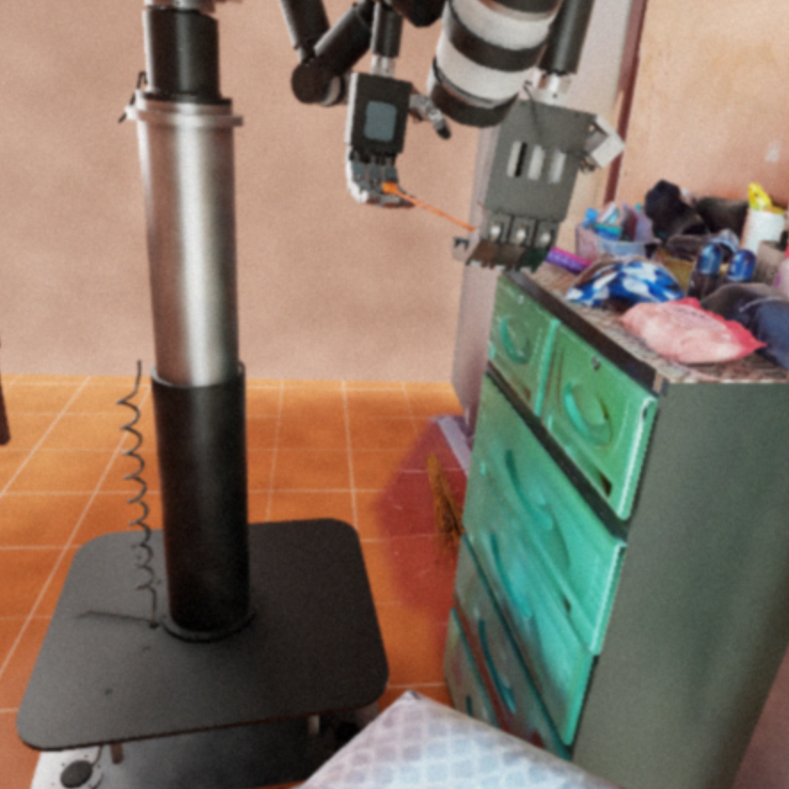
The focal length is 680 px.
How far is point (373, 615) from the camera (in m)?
1.41
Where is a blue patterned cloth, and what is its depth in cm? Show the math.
Position in the image: (604, 294)
Edges: (573, 282), (678, 282)
Size in the image = 678 - 573 = 105 px
Real size ~ 16.0 cm
Depth = focal length * real size / size in the image = 680 * 16.0 / 105 = 103.6 cm
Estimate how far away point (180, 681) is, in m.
1.21
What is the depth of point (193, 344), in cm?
108.4
